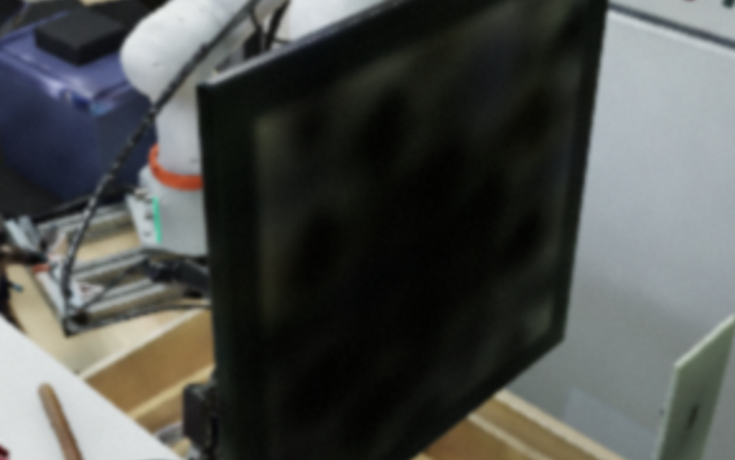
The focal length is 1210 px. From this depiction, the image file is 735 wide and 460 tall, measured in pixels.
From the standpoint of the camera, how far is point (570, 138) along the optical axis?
49.5 cm

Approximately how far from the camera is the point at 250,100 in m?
0.34

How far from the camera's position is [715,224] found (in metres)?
1.88

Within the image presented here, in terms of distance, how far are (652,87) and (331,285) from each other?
1526 mm

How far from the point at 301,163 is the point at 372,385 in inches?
4.59

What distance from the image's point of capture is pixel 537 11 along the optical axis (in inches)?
17.22

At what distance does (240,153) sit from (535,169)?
171mm

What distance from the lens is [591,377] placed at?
2175mm

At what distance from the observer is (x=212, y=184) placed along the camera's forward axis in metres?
0.34

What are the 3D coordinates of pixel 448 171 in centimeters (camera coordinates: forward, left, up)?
(43.4, -2.9, 2.1)

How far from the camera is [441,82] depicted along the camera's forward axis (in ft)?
1.34

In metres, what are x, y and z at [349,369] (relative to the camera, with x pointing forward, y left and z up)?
(0.436, 0.007, -0.050)

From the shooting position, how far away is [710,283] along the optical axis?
1.93m

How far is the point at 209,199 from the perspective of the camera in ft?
1.14

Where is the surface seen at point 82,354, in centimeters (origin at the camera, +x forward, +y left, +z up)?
(171.8, 40.9, -17.9)
